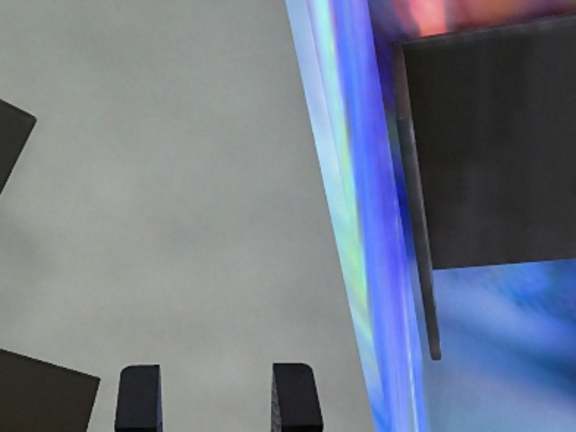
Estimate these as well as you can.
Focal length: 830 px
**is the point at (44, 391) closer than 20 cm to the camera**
no

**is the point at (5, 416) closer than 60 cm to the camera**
yes

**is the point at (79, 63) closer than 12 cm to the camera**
no

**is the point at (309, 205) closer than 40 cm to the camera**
yes

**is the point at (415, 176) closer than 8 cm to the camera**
no

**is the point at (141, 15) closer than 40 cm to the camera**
yes

